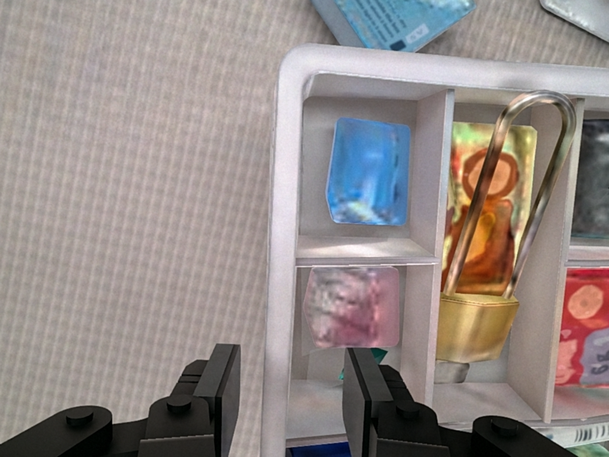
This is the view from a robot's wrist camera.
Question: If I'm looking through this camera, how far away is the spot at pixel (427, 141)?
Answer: 19.1 centimetres.

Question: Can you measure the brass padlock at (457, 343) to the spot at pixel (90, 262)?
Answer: 29.2 centimetres.

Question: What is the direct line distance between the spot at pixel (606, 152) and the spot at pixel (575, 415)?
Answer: 9.7 centimetres.

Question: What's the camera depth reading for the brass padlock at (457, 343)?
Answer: 20.5 centimetres.

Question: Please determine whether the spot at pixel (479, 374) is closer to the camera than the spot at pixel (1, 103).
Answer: Yep.

